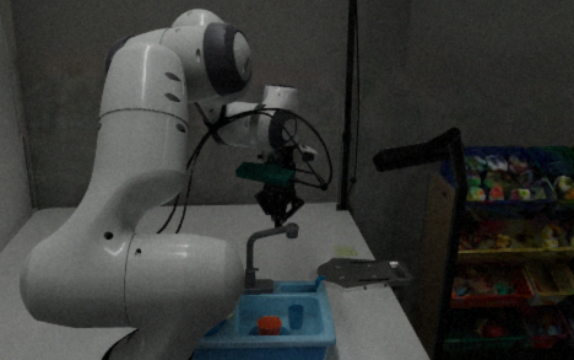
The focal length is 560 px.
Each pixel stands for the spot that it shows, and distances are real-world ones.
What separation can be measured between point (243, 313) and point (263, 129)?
508 mm

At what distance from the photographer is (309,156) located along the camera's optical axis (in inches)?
50.68

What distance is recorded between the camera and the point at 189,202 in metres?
2.212

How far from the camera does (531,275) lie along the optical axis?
2175 mm

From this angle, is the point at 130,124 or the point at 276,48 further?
the point at 276,48

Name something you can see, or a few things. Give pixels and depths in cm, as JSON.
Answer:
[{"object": "small blue tumbler", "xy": [296, 324], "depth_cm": 134.5}, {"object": "grey metal plate", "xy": [353, 280], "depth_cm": 162.2}, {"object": "grey faucet", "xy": [263, 284], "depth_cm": 140.7}]

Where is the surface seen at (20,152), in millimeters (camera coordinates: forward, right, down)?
(1998, -949, -96)

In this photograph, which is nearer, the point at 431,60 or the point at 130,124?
the point at 130,124

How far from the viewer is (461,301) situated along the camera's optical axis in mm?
2150

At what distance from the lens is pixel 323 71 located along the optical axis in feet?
6.850

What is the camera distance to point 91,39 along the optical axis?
6.508 ft

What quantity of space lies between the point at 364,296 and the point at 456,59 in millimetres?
1153

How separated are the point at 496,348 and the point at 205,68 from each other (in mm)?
1975

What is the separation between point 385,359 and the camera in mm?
1311

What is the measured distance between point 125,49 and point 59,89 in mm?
1480

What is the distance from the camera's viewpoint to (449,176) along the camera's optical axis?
2074mm

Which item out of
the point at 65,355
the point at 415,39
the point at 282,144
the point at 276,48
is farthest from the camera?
the point at 415,39

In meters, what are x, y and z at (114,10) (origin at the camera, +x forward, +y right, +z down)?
(1.958, -0.601, -0.591)
